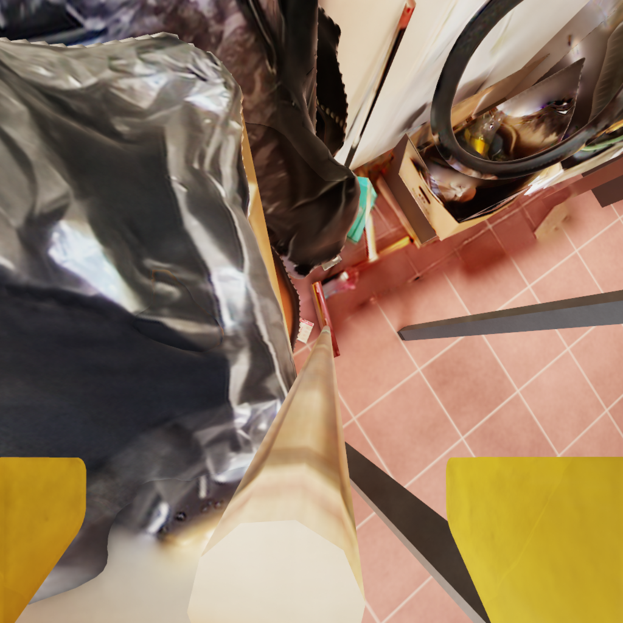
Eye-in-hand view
**Is the wooden stick at (299, 478) nearer than 4.3 cm to the camera or not? True or false?**
false

**please estimate depth for the surface at (128, 407)
(in cm)**
about 18.4 cm

**Which lies at a shorter distance from the camera: the surface at (125, 437) or the dustpan at (393, 50)?**
the surface at (125, 437)

**Work out how far the black ring at (447, 86) is from the camera's viewpoint. (in cm)**
about 87.3 cm

**the camera and the surface at (278, 274) more than 20 cm apart? True or false?**
true

**The surface at (101, 59) is less than 11 cm from camera, true? True or false?**
false

